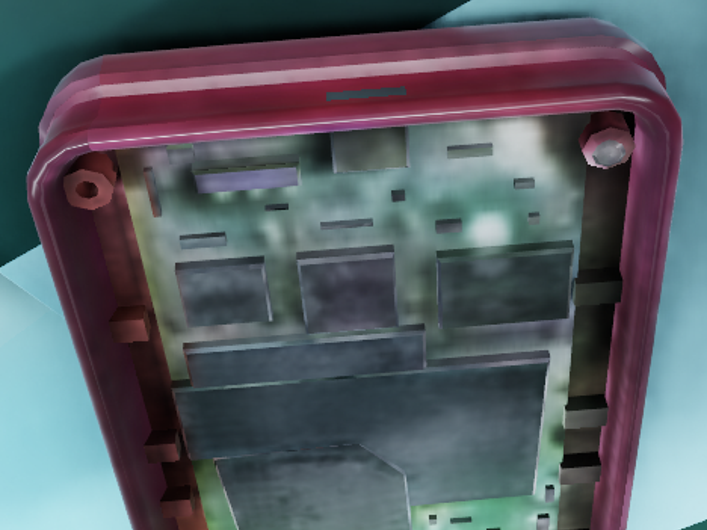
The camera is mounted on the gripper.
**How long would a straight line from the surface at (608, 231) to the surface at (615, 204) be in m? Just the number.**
0.003

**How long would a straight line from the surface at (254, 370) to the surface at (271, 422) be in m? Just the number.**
0.008

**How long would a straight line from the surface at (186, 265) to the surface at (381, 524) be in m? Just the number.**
0.045

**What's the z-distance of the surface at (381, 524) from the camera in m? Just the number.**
0.136

